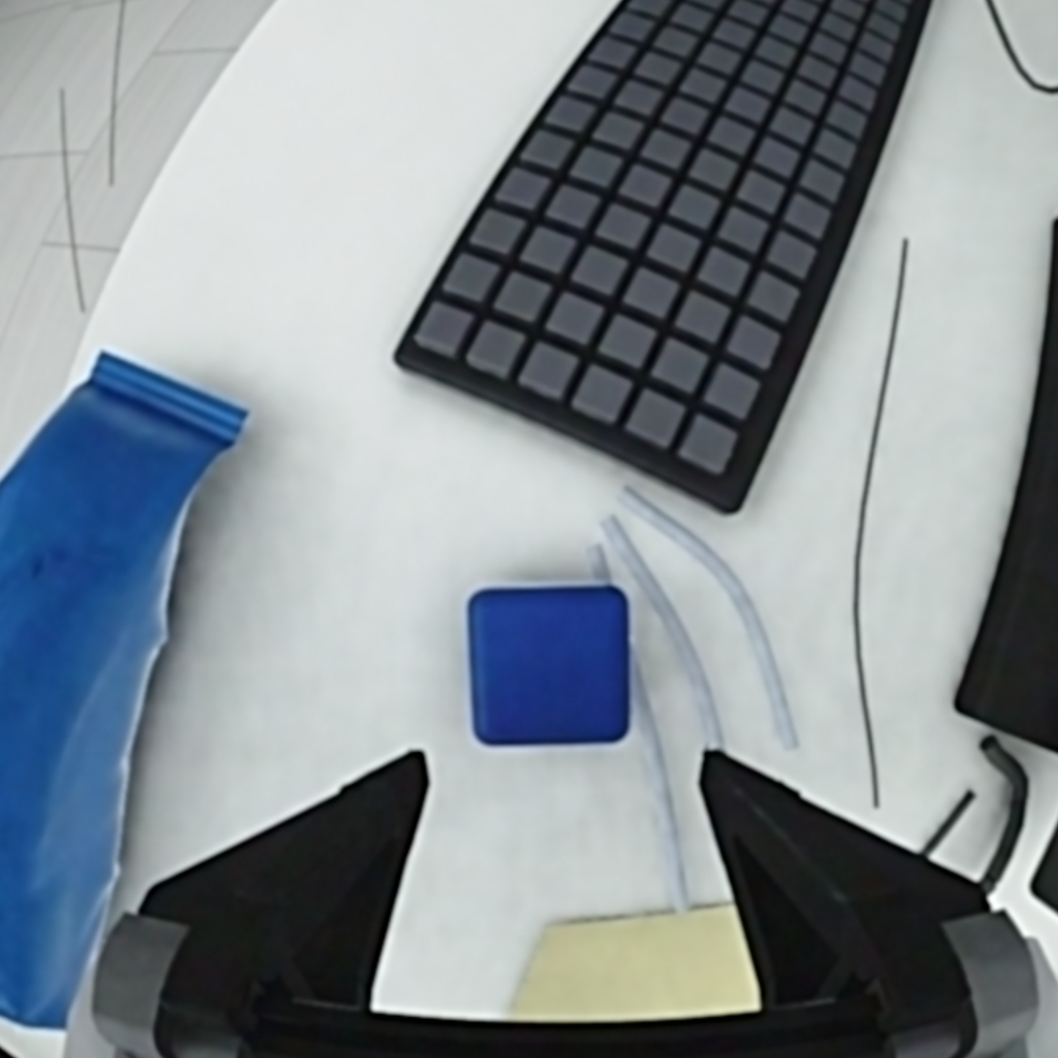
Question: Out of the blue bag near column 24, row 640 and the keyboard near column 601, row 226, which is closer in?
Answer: the blue bag

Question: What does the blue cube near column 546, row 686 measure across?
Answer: 4.5 centimeters

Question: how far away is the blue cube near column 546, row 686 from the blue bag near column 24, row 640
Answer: 15.0 centimeters

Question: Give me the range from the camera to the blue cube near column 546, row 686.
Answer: 17.7 centimeters

